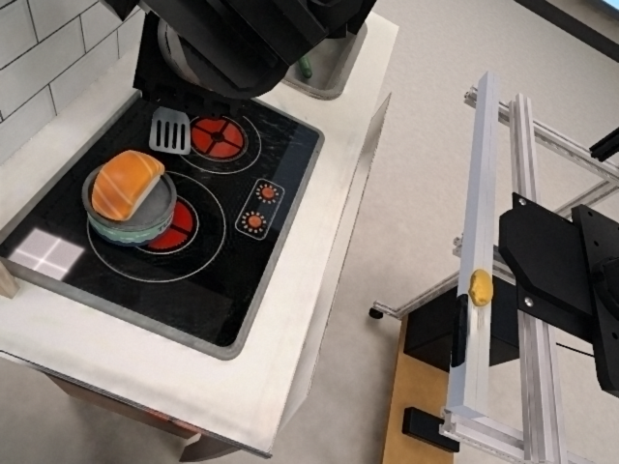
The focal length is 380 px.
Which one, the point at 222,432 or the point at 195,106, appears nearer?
the point at 222,432

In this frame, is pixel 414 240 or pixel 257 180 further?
pixel 414 240

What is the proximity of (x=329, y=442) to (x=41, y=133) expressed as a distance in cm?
89.2

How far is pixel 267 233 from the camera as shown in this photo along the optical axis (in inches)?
13.94

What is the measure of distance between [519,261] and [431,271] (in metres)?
1.012

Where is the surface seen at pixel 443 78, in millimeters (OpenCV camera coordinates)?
(696, -797, 1999)

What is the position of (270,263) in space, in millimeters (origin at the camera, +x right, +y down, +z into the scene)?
(-35, 28, 340)

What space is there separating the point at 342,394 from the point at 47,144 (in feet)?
2.934

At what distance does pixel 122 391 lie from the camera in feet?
0.847

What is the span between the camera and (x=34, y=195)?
0.980 feet

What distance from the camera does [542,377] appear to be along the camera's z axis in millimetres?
302

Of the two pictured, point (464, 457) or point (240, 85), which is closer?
point (240, 85)

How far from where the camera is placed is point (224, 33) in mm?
174

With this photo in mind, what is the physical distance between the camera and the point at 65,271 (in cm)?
27.9

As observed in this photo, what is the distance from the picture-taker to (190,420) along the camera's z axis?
264mm

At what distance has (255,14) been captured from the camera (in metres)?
0.149

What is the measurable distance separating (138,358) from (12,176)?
178mm
